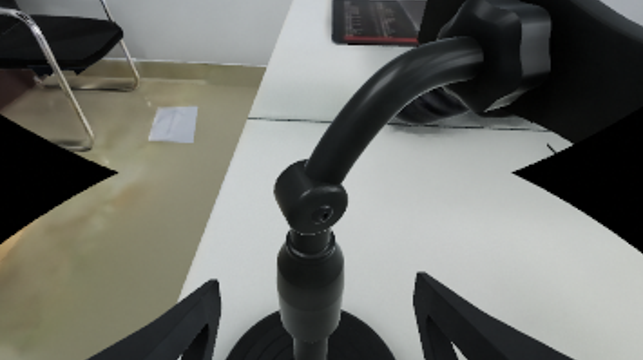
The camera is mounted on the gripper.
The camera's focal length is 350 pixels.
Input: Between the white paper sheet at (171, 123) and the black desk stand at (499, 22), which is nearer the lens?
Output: The black desk stand
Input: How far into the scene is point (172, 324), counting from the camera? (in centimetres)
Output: ~8.9 cm
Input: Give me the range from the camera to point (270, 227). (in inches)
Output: ~12.3 in
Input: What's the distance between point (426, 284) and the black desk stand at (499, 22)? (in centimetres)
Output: ~7.7 cm
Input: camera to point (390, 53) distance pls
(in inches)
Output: ~23.6 in
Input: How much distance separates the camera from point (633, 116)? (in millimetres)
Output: ~14 mm
